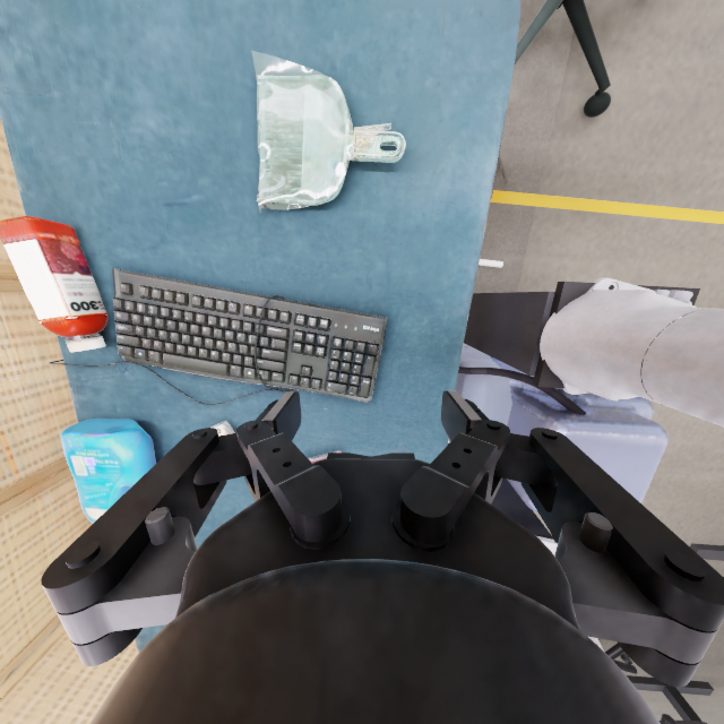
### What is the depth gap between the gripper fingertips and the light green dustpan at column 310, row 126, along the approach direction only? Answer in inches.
About 9.6 in

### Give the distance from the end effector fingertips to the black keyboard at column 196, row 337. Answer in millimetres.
About 377 mm

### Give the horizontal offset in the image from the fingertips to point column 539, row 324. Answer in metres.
Right: 0.280 m

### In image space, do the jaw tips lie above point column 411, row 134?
No

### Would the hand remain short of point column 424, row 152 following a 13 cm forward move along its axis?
Yes

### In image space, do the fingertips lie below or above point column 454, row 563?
Above

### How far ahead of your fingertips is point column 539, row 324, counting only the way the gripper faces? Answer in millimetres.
About 279 mm

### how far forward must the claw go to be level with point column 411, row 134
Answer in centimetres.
About 27.5 cm

